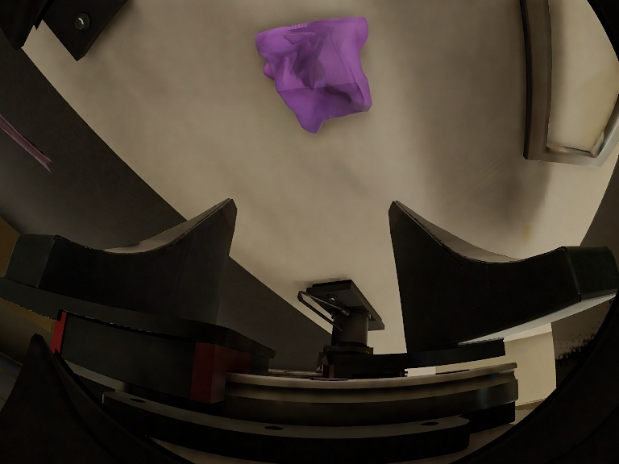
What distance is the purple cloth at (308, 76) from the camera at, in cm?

15.4 centimeters.

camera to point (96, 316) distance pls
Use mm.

31 millimeters.

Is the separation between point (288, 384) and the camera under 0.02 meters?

No.

